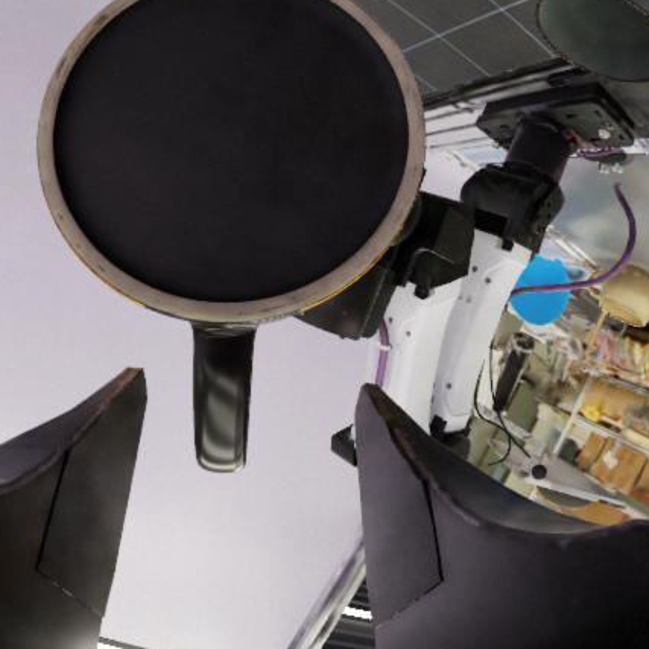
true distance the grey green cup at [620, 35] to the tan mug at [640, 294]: 59.6 centimeters.
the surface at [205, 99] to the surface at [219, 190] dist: 2.6 centimeters.
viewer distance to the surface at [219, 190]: 14.1 centimeters.
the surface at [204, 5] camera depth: 14.1 centimeters.
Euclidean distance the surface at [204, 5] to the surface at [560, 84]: 48.3 centimeters.
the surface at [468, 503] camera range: 7.7 centimeters.
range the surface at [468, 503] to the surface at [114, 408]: 7.3 centimeters.
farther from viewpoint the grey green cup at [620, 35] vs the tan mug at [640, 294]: The tan mug.
